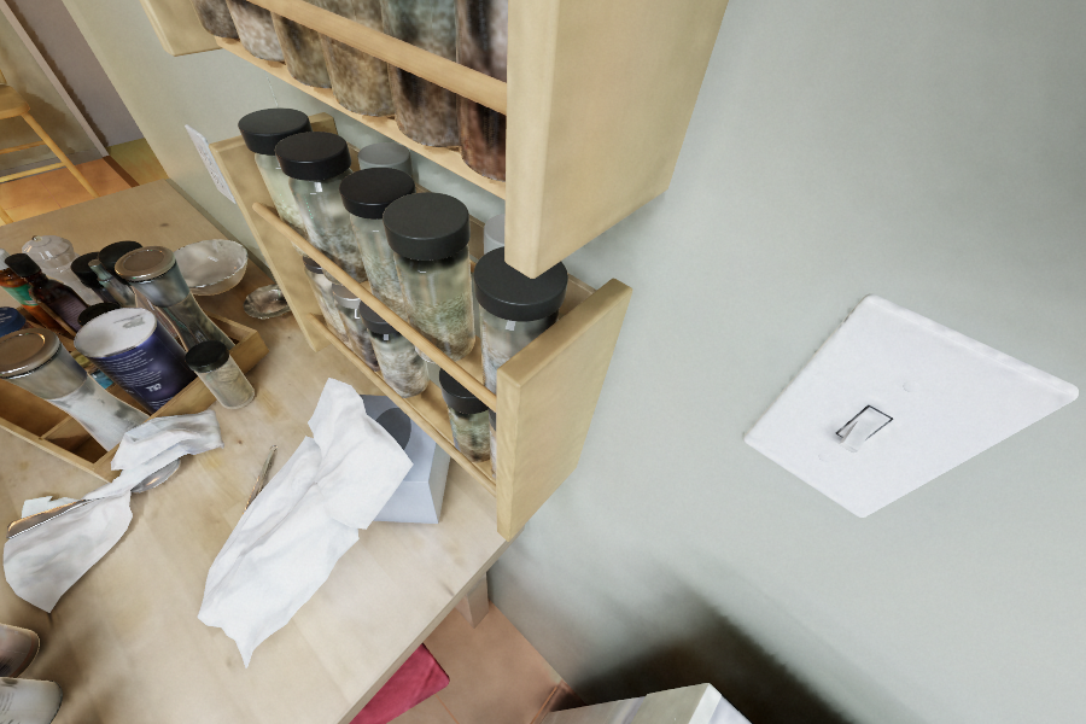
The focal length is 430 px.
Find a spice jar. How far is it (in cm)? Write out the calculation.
Location: (433, 223)
Opposite edges: (398, 278), (470, 275)
Size in the image = √((470 - 398)² + (278 - 275)²) = 72 px
True size ≈ 4.3 cm
Depth = focal length × true size / size in the image = 430 × 4.3 / 72 = 25.7 cm
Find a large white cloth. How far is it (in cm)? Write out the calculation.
Location: (291, 535)
Opposite edges: (233, 639), (372, 418)
Size in the image = √((372 - 233)² + (639 - 418)²) = 261 px
True size ≈ 27.1 cm
Depth = focal length × true size / size in the image = 430 × 27.1 / 261 = 44.6 cm
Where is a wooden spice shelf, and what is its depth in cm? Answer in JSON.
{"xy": [571, 372], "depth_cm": 24.2}
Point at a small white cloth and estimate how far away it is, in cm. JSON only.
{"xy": [34, 577], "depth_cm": 48.8}
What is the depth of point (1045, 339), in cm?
14.2
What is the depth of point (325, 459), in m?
0.484
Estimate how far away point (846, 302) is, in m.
0.176
